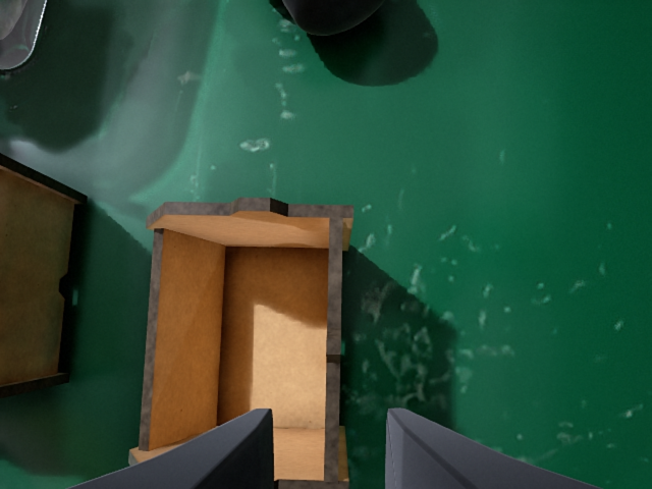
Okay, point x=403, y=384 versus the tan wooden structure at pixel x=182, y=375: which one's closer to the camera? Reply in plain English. Between the tan wooden structure at pixel x=182, y=375 and point x=403, y=384, the nearer to the camera turns out to be the tan wooden structure at pixel x=182, y=375.
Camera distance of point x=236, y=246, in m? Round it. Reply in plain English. Point x=236, y=246 lies at roughly 0.16 m from the camera.
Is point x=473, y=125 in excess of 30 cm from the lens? No.
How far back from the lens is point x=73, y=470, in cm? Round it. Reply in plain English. From the viewpoint of this photo, point x=73, y=470 is 16 cm away.
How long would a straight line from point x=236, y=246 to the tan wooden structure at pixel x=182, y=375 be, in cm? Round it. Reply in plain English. The real-world distance between point x=236, y=246 and the tan wooden structure at pixel x=182, y=375 is approximately 4 cm.
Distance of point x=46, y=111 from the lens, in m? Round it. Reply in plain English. Point x=46, y=111 sits 0.18 m from the camera.
